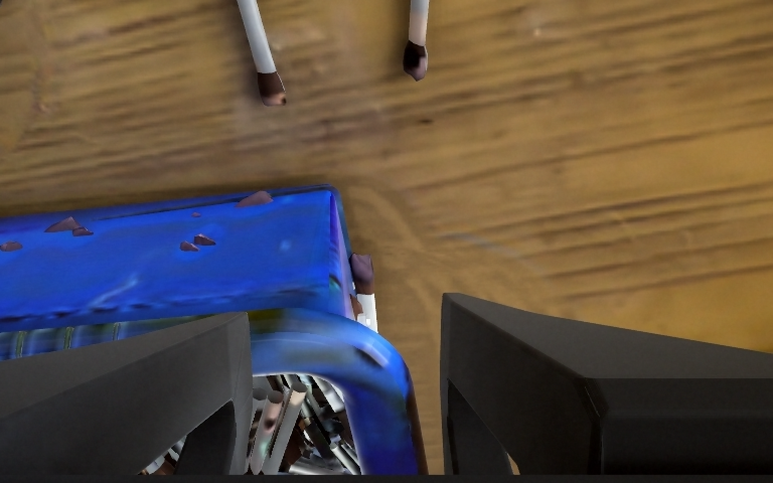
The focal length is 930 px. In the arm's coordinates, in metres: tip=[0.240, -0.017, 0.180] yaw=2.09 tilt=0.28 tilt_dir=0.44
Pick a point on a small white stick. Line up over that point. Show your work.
Small white stick: pixel (416, 67)
Going straight down, the gripper lands at: (370, 58)
Error right in the image ≈ 0.009 m
Error up in the image ≈ 0.000 m
Image right, in the arm's axes = (cos(yaw), sin(yaw)) = (cos(2.09), sin(2.09)) = (-0.496, 0.868)
Image up, in the arm's axes = (-sin(yaw), cos(yaw)) = (-0.868, -0.496)
Move = error right × image right + error up × image up = 0.009 × (-0.496, 0.868) + 0.000 × (-0.868, -0.496) = (-0.004, 0.008) m
New position = tip + move = (0.240, -0.017) + (-0.004, 0.008) = (0.236, -0.009) m
Distance to move = √((-0.004)² + 0.008²) = 0.009 m
Lined up already (within 0.02 m)? 0.009 < 0.02, so yes
